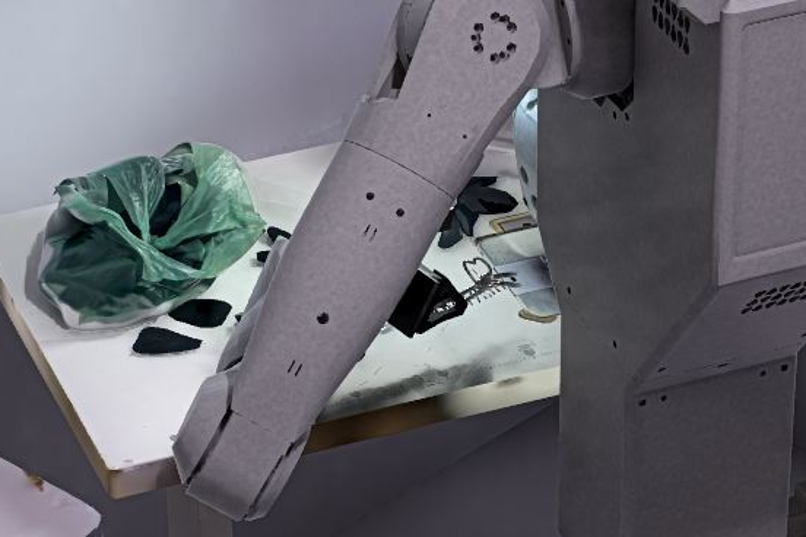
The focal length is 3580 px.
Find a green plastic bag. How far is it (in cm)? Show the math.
Location: (210, 216)
Endpoints: (38, 272), (259, 199)
Size in the image = √((259 - 38)² + (272 - 199)²) = 233 px
Physical size ≈ 26.0 cm
Distance = focal length · physical size / size in the image = 3580 · 26.0 / 233 = 399.5 cm
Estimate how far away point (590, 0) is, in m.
3.154
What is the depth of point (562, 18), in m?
3.173
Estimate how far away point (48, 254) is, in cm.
387.5
